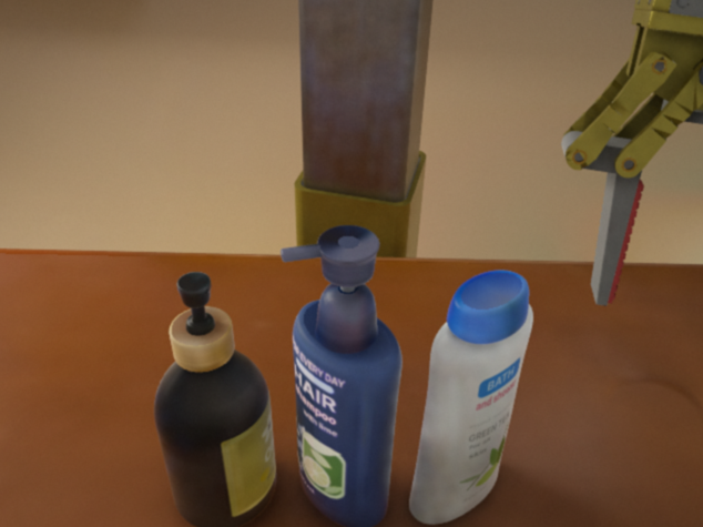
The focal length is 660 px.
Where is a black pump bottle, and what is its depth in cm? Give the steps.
Pixel: (213, 429)
Edge pixels: (163, 454), (272, 431)
Size in pixels = sqrt((272 - 163)^2 + (454 - 431)^2) = 111 px
True size ≈ 7.2 cm
Depth = focal length * true size / size in pixels = 660 * 7.2 / 111 = 42.8 cm
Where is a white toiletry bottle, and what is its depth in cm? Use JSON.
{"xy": [476, 394], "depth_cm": 41.9}
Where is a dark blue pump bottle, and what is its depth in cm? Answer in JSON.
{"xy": [358, 397], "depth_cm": 39.9}
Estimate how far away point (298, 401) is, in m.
0.442
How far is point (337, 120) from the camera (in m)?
0.726
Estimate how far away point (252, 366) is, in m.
0.446
